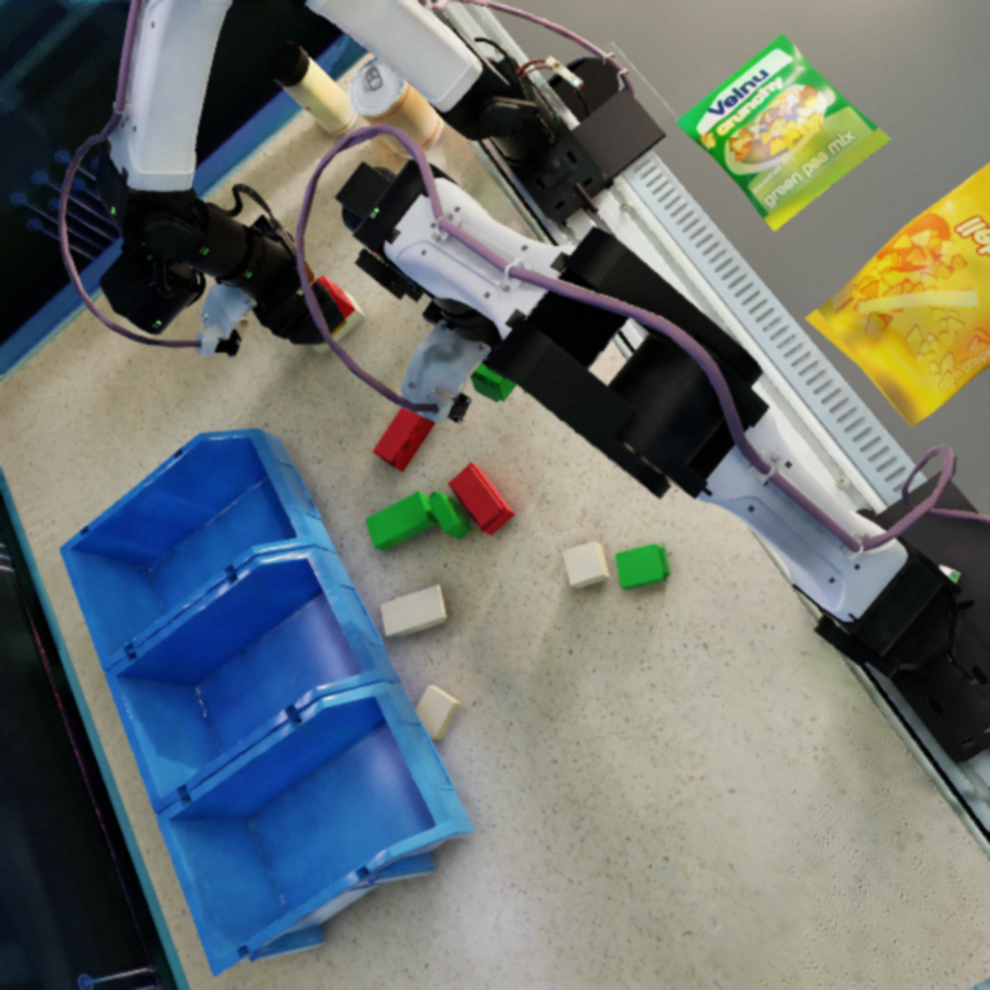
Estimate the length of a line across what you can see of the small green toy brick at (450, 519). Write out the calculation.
True span ≈ 5.2 cm
Opposite edges: (435, 492), (461, 538)
Span in pixels = sqrt((461 - 435)^2 + (538 - 492)^2) = 53 px
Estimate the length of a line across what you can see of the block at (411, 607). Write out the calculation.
True span ≈ 3.5 cm
Opposite edges: (407, 595), (419, 630)
Span in pixels = sqrt((419 - 407)^2 + (630 - 595)^2) = 37 px
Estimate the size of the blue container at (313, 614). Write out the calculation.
True span ≈ 25.2 cm
Opposite edges: (125, 730), (363, 602)
Span in pixels = sqrt((363 - 125)^2 + (730 - 602)^2) = 270 px
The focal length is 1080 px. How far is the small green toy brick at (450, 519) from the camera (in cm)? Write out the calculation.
Depth = focal length * true span / span in pixels = 1080 * 5.2 / 53 = 106.0 cm
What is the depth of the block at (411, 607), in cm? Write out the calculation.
Depth = focal length * true span / span in pixels = 1080 * 3.5 / 37 = 102.2 cm
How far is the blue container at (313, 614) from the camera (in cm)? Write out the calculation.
Depth = focal length * true span / span in pixels = 1080 * 25.2 / 270 = 100.8 cm
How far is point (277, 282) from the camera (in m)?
1.031
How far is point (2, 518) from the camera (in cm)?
134.2
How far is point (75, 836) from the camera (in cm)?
111.0
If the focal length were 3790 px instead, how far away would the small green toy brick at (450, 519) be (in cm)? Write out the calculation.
Depth = focal length * true span / span in pixels = 3790 * 5.2 / 53 = 371.8 cm
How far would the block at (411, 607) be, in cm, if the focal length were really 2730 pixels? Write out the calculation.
Depth = focal length * true span / span in pixels = 2730 * 3.5 / 37 = 258.2 cm
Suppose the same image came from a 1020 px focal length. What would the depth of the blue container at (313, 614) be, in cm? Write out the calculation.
Depth = focal length * true span / span in pixels = 1020 * 25.2 / 270 = 95.2 cm
